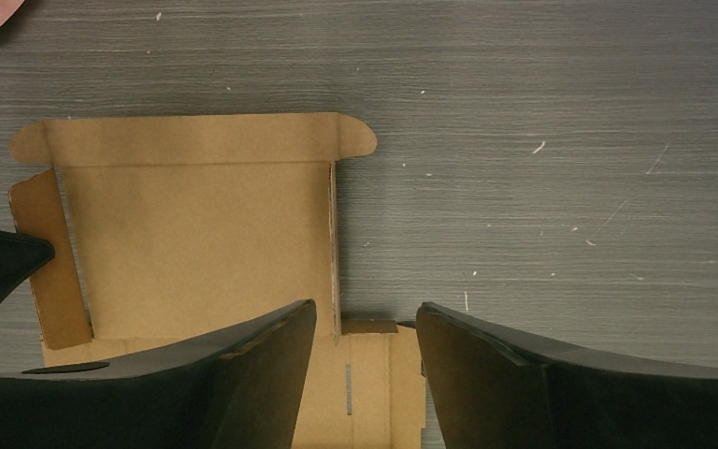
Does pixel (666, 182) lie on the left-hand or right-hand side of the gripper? right
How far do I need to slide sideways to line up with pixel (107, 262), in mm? left by 185 mm
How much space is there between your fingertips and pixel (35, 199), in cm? 21.4 cm
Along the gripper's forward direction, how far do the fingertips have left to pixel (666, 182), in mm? 120 mm
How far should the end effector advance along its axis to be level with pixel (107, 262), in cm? 7.2 cm
